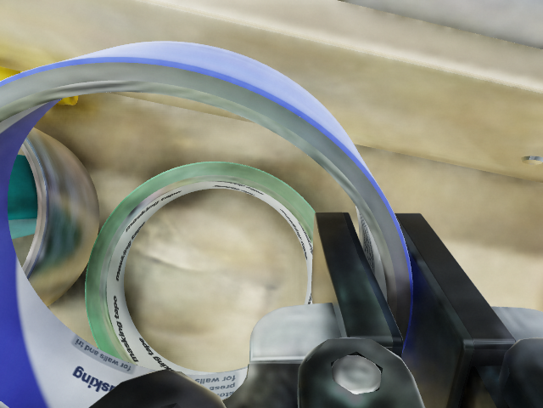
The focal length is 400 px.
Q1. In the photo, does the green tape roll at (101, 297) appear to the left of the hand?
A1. yes

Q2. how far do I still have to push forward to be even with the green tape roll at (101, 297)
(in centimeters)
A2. 4.0 centimeters

